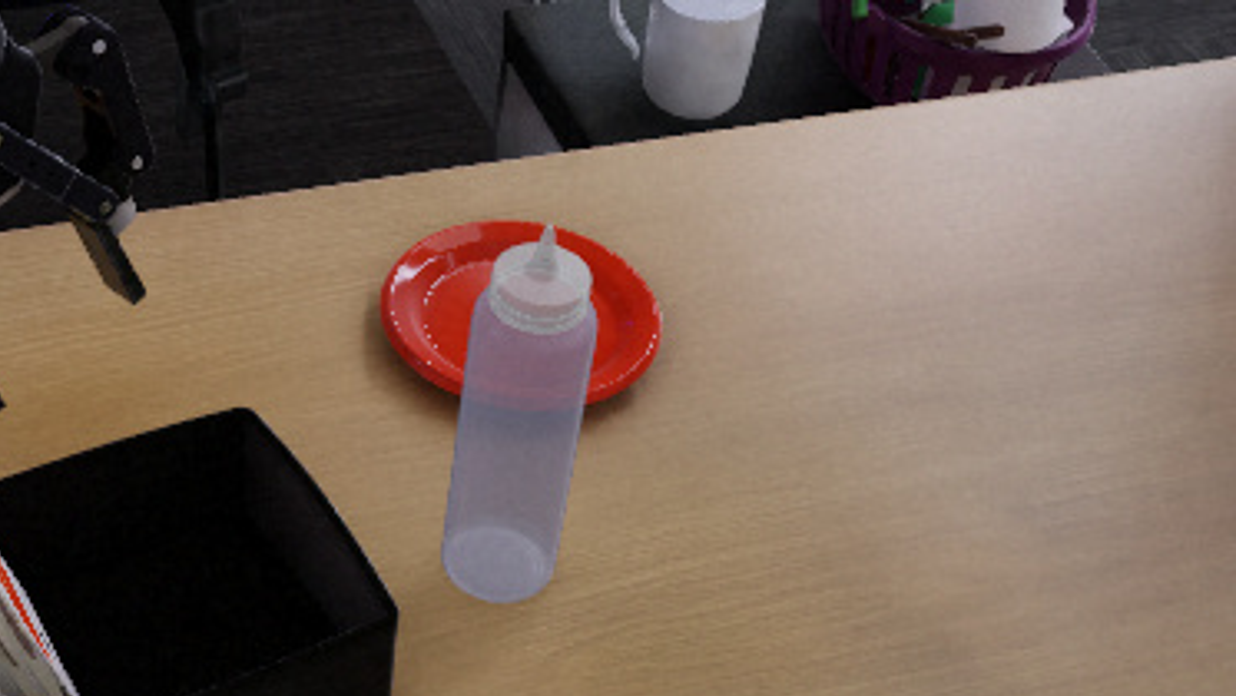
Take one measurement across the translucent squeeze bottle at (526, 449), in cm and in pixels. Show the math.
Physical size ≈ 5.0 cm
Endpoints: (454, 438), (572, 457)
Size in pixels = √((572 - 454)² + (457 - 438)²) = 120 px
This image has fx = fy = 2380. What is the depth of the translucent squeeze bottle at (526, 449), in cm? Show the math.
Depth = focal length × physical size / size in pixels = 2380 × 5.0 / 120 = 99.2 cm
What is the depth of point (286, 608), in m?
1.02
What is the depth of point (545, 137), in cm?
158.1
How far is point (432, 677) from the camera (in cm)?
100.5
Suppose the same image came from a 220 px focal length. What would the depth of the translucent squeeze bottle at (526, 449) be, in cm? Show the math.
Depth = focal length × physical size / size in pixels = 220 × 5.0 / 120 = 9.2 cm
